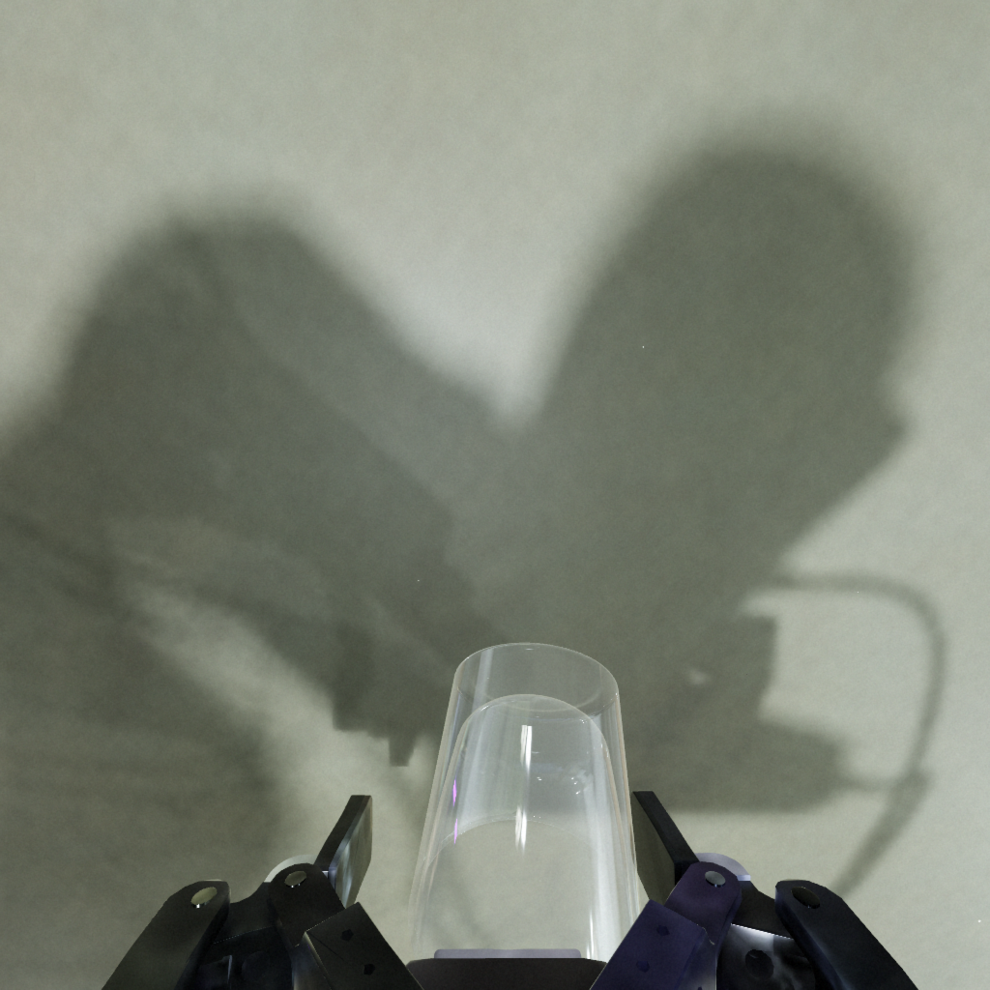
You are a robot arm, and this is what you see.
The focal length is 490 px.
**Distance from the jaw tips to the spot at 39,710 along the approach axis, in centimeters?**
approx. 1.0cm

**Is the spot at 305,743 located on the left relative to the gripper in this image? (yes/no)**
yes

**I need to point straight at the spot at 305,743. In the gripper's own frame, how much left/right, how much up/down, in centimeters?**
left by 7.6cm, up by 1.3cm

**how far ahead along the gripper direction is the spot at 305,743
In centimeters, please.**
approx. 1.6cm

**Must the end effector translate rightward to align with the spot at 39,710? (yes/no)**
no

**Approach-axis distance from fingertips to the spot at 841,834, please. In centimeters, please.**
approx. 3.2cm

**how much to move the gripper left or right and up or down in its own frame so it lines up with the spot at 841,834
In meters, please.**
right by 0.142m, down by 0.030m

